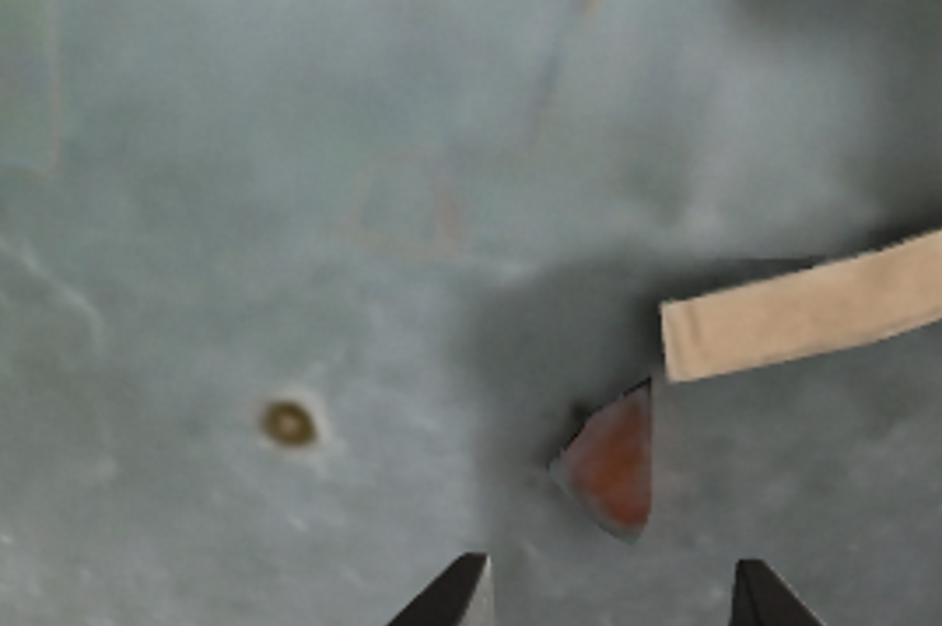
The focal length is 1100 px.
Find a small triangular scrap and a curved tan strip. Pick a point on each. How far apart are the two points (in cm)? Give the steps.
Small triangular scrap: at (597, 459), depth ≈ 16.0 cm
Curved tan strip: at (828, 316), depth ≈ 14.8 cm
Difference across the image ≈ 3.8 cm
Depth difference = 16.0 - 14.8 = 1.2 cm
Straight-line distance = √(difference across the image² + depth difference²) = √(3.8² + 1.2²) = 4.0 cm
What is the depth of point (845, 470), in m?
0.16
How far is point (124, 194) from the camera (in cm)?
14.3
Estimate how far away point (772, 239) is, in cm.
14.7
